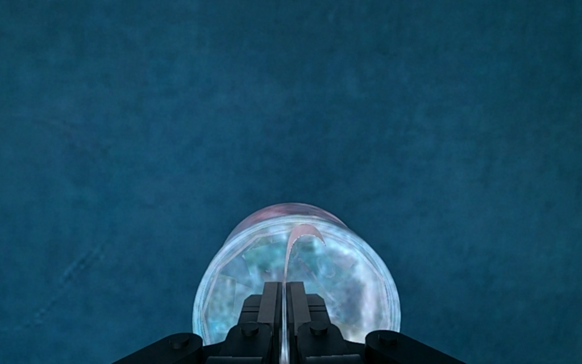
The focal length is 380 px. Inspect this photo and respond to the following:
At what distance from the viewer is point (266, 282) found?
146mm

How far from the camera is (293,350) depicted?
115 millimetres

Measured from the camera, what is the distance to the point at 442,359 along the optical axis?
0.303 ft

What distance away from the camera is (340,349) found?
9.7 centimetres

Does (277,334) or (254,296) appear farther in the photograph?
(254,296)

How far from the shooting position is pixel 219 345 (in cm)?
10.9

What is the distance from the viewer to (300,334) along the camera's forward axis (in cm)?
10.5

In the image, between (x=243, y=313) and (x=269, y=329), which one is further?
(x=243, y=313)

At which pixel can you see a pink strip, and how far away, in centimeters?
[304, 229], 14.8 centimeters

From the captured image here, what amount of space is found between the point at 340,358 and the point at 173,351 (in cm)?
4.3

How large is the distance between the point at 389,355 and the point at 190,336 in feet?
0.172

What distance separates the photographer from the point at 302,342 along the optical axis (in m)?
0.101

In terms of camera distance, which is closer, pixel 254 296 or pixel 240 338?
pixel 240 338

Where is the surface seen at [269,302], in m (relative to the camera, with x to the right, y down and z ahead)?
(-0.007, 0.040, 0.128)

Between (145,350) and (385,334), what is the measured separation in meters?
0.062

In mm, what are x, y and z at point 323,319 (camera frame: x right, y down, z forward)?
(11, 45, 124)

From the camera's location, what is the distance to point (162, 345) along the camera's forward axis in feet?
0.327
